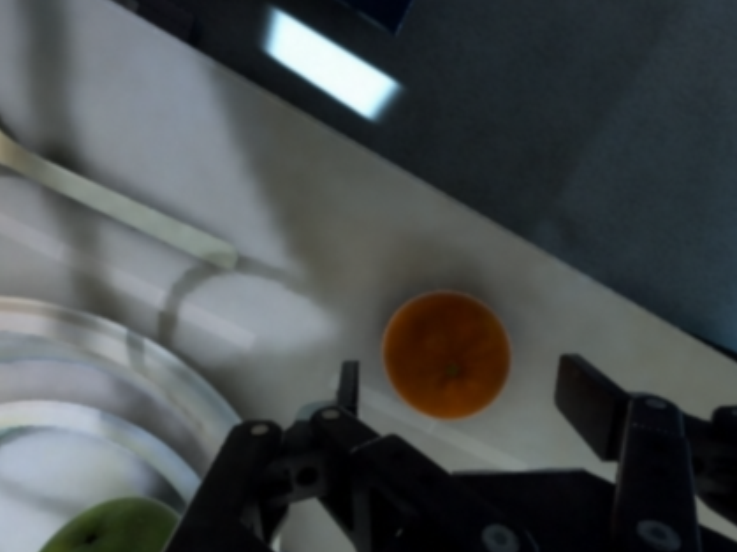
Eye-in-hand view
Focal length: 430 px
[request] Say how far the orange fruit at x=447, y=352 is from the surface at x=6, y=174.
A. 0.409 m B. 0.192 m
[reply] B.
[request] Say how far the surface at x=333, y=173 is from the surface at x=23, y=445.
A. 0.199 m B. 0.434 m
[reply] A.
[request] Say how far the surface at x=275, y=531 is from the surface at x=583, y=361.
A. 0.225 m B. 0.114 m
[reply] B.
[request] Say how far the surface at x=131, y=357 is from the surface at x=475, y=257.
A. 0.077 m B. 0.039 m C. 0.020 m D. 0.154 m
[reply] D.
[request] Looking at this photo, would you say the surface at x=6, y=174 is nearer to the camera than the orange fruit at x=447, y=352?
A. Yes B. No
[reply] B.
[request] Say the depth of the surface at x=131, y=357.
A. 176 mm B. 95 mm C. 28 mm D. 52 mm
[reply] A.
